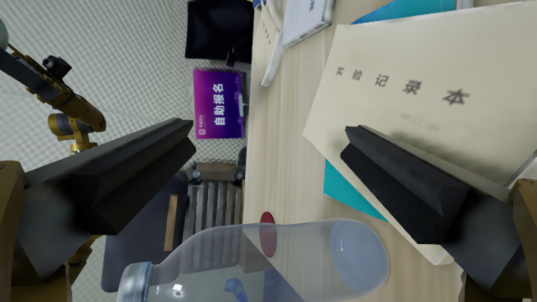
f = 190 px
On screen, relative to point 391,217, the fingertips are higher.
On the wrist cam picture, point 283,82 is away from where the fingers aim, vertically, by 2.3 cm up.
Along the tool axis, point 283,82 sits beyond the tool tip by 31.5 cm.
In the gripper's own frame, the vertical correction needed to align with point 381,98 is 1.9 cm up.
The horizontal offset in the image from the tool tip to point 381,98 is 9.3 cm right.
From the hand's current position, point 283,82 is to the right.
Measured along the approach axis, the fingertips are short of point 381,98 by 3.4 cm.
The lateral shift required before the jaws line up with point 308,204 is 6.2 cm right.
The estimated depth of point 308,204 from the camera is 29.6 cm.
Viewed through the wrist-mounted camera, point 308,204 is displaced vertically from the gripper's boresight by 14.9 cm down.
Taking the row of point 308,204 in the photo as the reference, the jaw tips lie above it.
